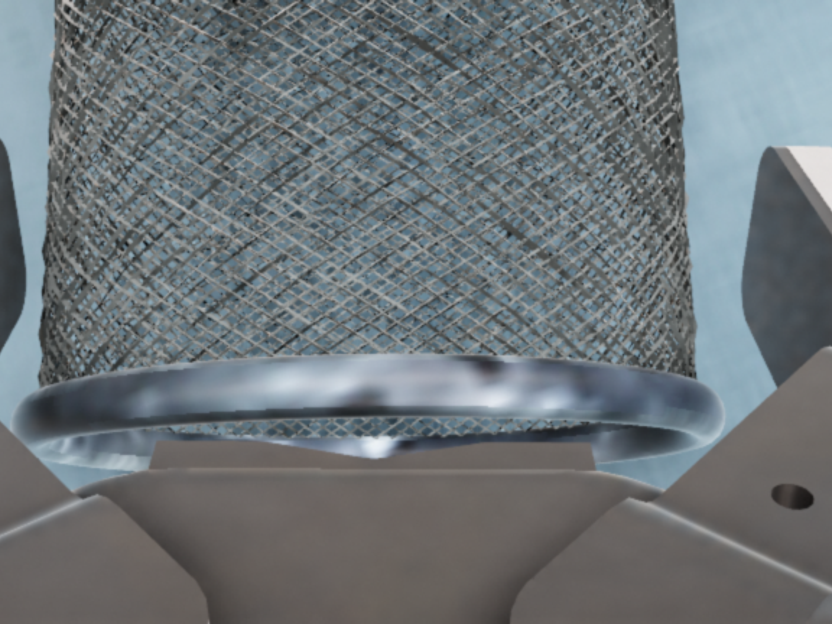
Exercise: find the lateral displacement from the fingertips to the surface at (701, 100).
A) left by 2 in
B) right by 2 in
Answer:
B
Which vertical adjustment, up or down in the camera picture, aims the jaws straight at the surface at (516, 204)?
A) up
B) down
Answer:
B
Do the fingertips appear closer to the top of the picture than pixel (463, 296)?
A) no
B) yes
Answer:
B
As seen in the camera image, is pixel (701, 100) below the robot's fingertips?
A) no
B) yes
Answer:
A
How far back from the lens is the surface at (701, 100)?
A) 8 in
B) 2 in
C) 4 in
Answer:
A
